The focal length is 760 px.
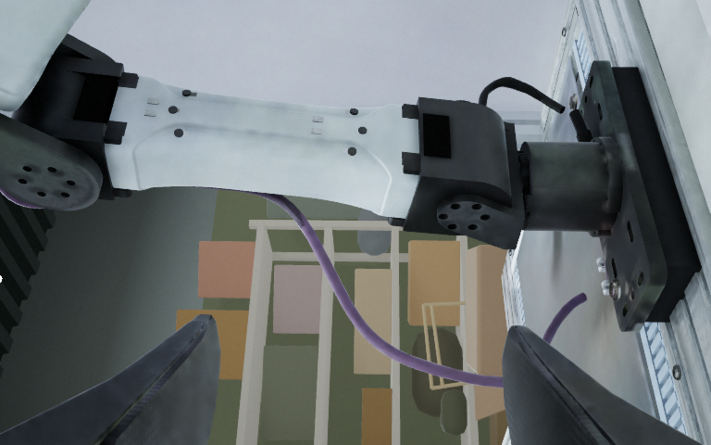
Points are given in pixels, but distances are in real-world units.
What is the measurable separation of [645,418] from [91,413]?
2.82 inches

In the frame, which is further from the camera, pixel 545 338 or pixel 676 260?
pixel 545 338

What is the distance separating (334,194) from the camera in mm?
505

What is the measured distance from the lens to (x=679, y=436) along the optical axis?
0.309ft

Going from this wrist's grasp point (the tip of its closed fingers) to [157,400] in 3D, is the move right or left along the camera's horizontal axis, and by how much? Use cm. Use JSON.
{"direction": "left", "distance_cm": 2.9}

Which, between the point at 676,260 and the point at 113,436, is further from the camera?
the point at 676,260

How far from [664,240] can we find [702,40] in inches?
4.76

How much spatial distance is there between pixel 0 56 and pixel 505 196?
0.997 ft

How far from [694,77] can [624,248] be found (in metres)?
0.114

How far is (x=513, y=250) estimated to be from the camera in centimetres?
106.5

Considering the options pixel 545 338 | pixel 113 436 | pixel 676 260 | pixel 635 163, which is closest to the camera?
pixel 113 436

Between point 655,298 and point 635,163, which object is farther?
point 635,163

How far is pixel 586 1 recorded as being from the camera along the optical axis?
2.290ft

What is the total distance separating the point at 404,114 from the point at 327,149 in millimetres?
60

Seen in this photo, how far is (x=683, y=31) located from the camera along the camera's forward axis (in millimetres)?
479

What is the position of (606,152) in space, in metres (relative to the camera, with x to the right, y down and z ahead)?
(0.167, -0.046, 0.504)

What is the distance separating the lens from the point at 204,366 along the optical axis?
0.441 feet

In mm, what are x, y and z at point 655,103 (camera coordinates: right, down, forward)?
(206, -82, 521)

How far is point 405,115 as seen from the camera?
499 millimetres

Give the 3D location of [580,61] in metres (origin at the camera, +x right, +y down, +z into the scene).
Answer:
(0.214, -0.153, 0.725)

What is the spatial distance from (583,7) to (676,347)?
0.366 metres

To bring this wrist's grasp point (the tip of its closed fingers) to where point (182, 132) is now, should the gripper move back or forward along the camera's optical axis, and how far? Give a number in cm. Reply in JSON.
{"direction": "forward", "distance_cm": 32.5}

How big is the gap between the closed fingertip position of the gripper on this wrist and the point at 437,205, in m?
0.355

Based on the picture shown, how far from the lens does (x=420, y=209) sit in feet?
1.635

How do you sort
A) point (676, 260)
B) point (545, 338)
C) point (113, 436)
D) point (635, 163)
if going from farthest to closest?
point (545, 338) > point (635, 163) > point (676, 260) > point (113, 436)

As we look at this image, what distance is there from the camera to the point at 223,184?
502 millimetres

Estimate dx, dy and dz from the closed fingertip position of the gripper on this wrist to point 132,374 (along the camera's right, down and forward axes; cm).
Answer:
(-3.4, 0.5, -3.3)
